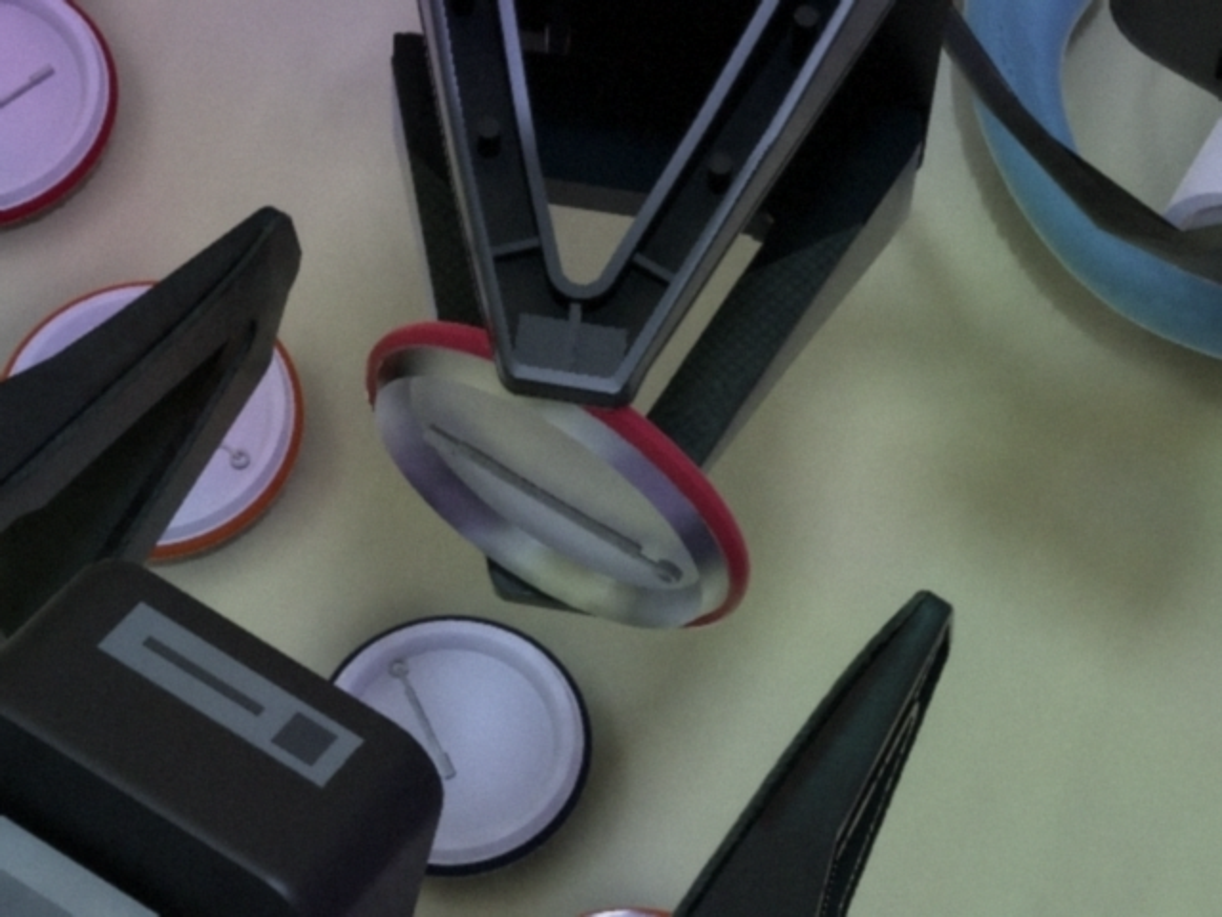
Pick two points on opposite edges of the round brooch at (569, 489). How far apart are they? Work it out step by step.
Physical span ≈ 5.0 cm
Endpoints: (364, 383), (750, 583)
Span in the image = sqrt((750 - 364)^2 + (583 - 383)^2) = 435 px
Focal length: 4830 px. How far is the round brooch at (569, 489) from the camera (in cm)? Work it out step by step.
Distance from the camera = focal length * physical span / span in the image = 4830 * 5.0 / 435 = 55.5 cm
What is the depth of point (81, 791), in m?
0.436
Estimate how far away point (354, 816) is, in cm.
43.6
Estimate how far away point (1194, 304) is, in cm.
76.4
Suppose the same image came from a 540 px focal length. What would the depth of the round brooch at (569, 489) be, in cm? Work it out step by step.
Distance from the camera = focal length * physical span / span in the image = 540 * 5.0 / 435 = 6.2 cm
